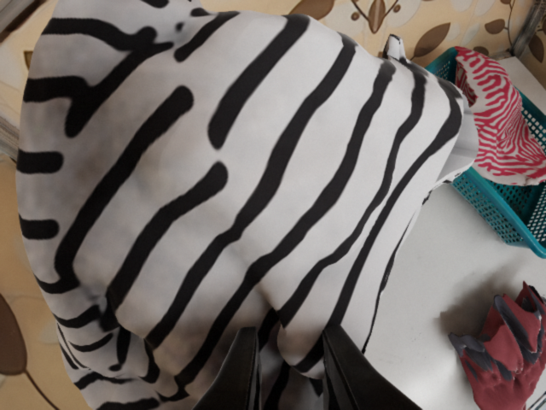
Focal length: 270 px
Q: For this image, determine the depth of the teal plastic basket seen at (529,238).
(A) 5.1 inches (B) 9.8 inches
A: (B) 9.8 inches
Q: Could you work out how far sideways the hand must move to line up with the teal plastic basket seen at (529,238)?
(A) 13.6 inches right (B) 13.6 inches left
A: (A) 13.6 inches right
